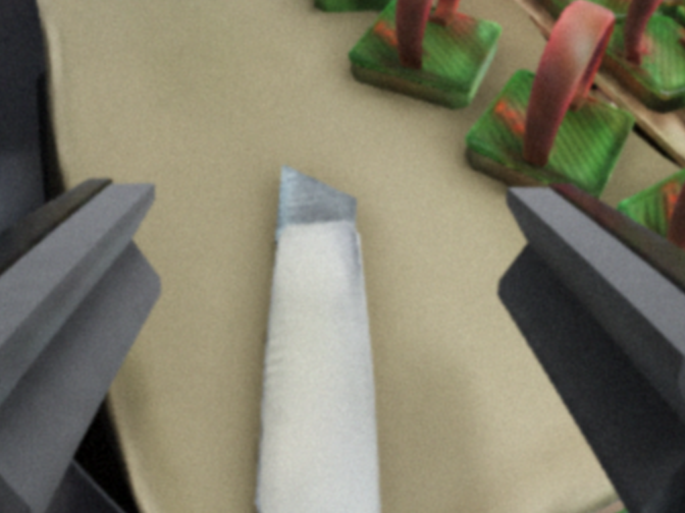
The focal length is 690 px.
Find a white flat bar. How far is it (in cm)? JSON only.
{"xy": [314, 448], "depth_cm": 13.1}
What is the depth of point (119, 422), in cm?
14.2
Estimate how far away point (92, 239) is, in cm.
8.1
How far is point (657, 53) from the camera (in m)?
0.225
